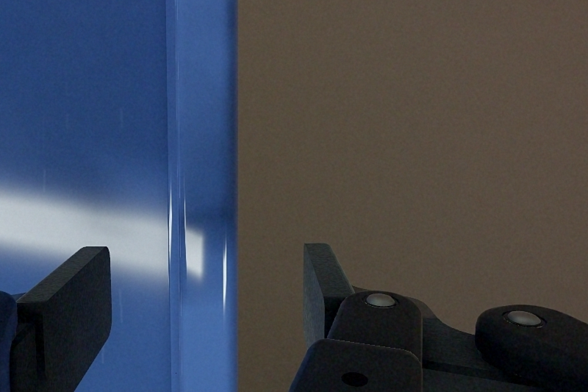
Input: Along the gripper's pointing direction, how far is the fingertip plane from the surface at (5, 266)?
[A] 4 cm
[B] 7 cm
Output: A
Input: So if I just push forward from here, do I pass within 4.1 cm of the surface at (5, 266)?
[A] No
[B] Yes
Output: A
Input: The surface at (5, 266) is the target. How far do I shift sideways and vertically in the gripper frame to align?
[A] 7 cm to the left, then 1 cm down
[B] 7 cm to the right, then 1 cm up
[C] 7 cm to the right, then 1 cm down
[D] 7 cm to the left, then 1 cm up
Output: A
